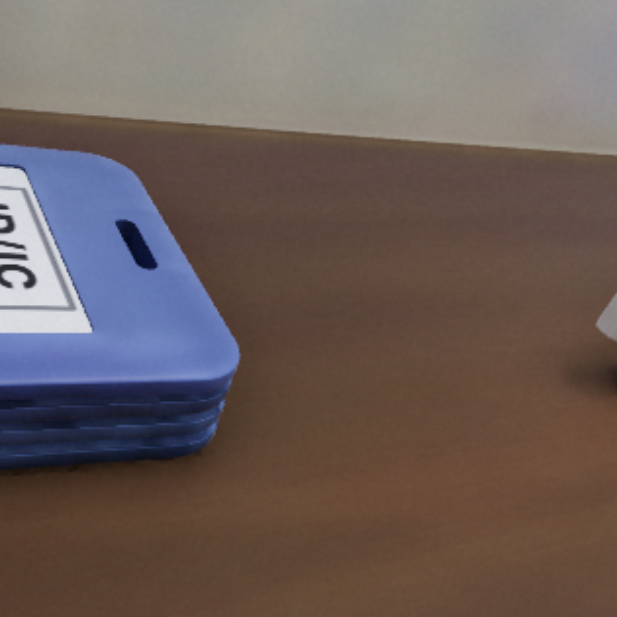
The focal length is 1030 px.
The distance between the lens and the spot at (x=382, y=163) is 27.6 cm.
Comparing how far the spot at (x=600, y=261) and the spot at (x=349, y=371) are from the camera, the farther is the spot at (x=600, y=261).
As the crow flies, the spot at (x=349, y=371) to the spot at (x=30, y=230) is 6.1 cm.
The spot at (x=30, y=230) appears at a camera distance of 16.3 cm.
